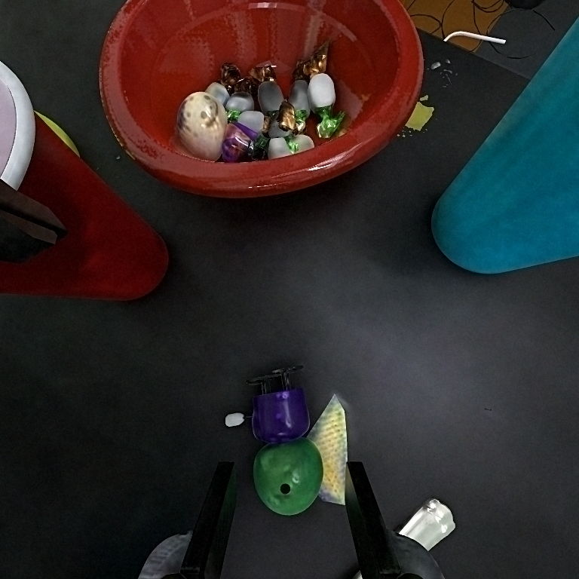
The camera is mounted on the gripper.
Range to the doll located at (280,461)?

Approx. 107 millimetres.

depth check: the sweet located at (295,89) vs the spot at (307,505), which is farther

The sweet located at (295,89).

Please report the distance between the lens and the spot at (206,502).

Approx. 84 millimetres.

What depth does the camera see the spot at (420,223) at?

Approx. 159 millimetres.

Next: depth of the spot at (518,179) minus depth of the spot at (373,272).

Approx. -64 millimetres.

